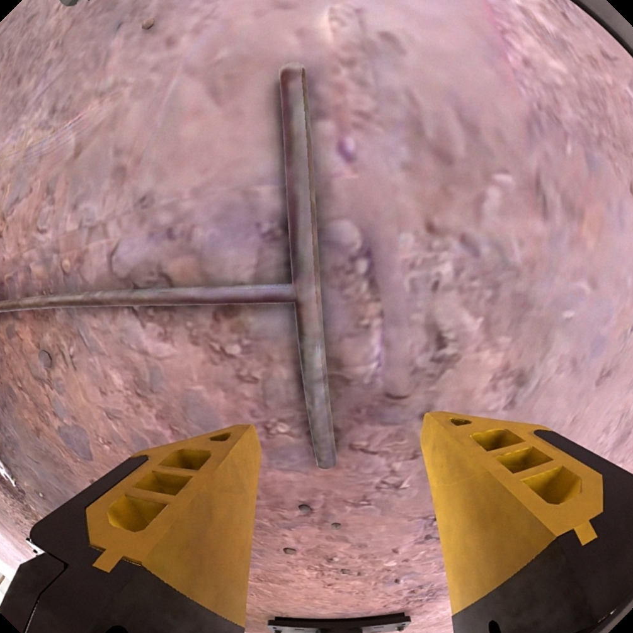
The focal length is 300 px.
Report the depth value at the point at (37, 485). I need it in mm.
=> 197
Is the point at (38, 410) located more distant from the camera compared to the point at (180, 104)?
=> Yes.
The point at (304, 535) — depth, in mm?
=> 173
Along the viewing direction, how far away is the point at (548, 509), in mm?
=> 30
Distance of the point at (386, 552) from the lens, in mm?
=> 181
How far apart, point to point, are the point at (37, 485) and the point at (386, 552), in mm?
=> 386
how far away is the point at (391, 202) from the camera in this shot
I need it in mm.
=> 109
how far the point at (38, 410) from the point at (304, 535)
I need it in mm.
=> 231
